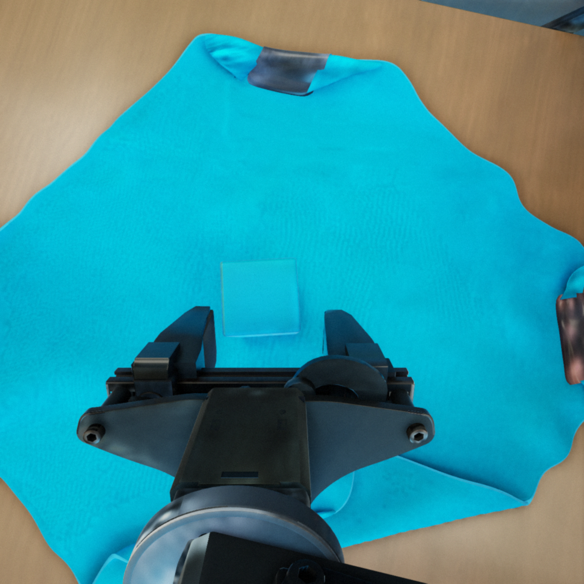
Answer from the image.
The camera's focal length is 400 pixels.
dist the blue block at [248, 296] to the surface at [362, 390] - 58mm
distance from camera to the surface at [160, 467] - 117mm
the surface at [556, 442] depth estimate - 203mm
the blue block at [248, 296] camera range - 154mm
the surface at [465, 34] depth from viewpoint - 236mm
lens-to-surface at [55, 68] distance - 232mm
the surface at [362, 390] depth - 119mm
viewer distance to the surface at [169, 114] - 224mm
